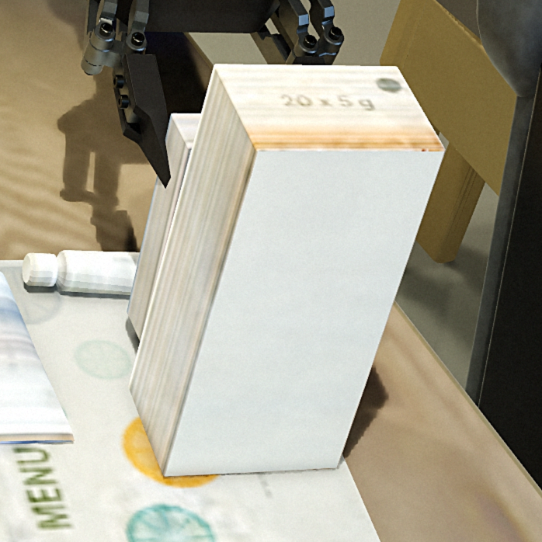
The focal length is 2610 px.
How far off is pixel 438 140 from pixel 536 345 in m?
0.225

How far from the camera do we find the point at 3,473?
3.297ft

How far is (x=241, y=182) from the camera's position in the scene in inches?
37.11

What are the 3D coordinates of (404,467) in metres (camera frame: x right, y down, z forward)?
(0.054, 0.080, 1.067)

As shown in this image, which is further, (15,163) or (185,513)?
(15,163)

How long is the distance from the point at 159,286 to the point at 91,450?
0.070m

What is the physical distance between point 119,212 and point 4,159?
0.057 metres

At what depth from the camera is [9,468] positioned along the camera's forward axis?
1.008 m

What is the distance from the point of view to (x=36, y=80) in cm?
120.3

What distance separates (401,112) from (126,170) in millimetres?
230

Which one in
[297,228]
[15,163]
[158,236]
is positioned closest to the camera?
[297,228]

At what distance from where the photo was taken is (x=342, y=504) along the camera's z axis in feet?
3.409

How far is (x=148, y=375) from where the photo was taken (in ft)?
3.402

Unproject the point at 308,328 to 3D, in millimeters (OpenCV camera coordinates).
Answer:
(14, 22, 995)

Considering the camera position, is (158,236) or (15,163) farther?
(15,163)

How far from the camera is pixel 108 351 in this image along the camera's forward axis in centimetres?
107.3

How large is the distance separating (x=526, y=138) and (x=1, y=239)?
232 mm

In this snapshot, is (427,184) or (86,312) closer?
(427,184)

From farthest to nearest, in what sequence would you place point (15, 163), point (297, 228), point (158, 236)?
1. point (15, 163)
2. point (158, 236)
3. point (297, 228)

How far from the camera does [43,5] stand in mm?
1250

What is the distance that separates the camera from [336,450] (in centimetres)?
104.5

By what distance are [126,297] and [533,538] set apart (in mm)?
199

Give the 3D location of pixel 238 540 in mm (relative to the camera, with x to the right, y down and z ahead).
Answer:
(-12, 104, 1010)
